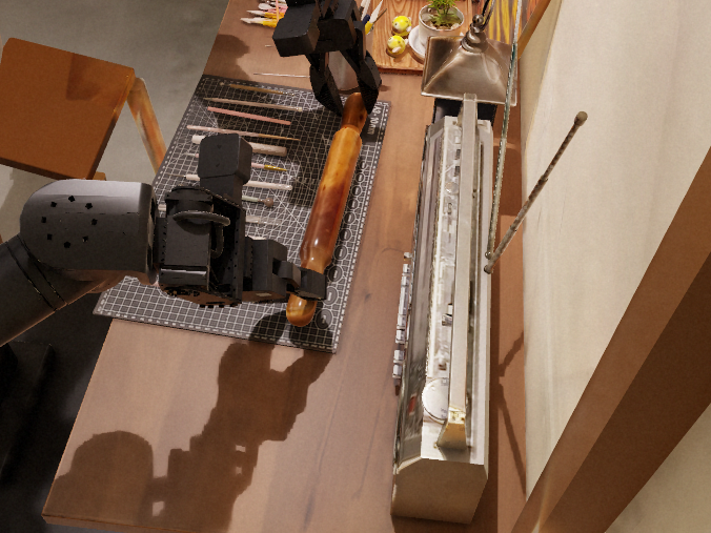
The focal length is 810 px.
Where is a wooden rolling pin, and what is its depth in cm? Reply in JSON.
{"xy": [331, 209], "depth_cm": 103.9}
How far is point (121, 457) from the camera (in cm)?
86.9
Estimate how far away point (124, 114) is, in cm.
226.3
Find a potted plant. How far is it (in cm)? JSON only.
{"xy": [434, 21], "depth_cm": 128.6}
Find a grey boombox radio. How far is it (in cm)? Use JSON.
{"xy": [446, 227], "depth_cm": 90.5}
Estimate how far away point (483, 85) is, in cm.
101.9
